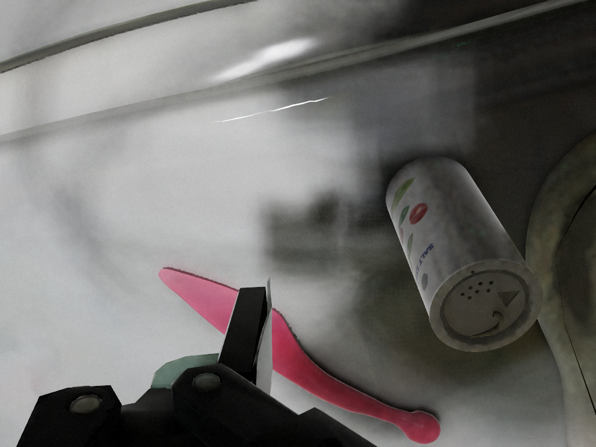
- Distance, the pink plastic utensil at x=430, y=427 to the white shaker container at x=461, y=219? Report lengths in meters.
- They're about 0.165 m apart.
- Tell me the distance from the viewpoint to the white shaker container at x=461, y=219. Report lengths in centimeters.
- It's about 27.2 cm away.
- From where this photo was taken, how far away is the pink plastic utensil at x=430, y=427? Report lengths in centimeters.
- Maybe 39.0 cm.
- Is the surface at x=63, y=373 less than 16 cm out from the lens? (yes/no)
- no
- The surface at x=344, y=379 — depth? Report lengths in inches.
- I'd estimate 15.4 in.
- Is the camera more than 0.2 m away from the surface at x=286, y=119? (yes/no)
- yes
